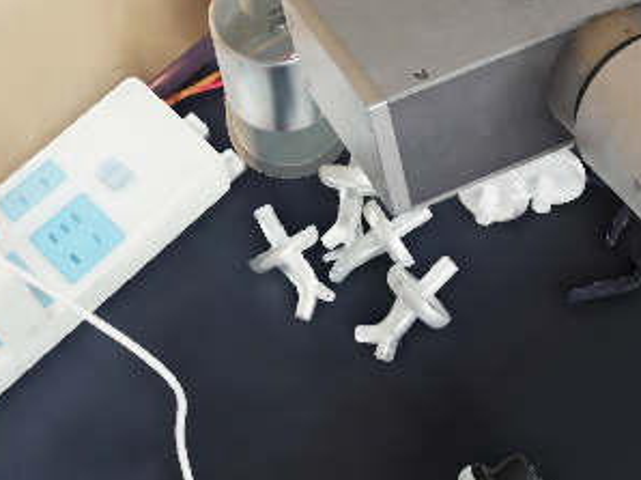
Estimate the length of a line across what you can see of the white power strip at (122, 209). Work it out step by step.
True span ≈ 7.4 cm
Edges: (58, 137), (160, 251)
Span in the image = √((160 - 58)² + (251 - 137)²) = 153 px
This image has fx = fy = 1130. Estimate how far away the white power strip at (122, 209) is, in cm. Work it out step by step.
Distance from the camera = focal length × true span / span in the image = 1130 × 7.4 / 153 = 54.7 cm
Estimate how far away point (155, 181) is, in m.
0.530
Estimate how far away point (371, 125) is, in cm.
31.9
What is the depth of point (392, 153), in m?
0.326
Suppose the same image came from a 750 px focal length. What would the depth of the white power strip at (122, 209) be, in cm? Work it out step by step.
Distance from the camera = focal length × true span / span in the image = 750 × 7.4 / 153 = 36.3 cm
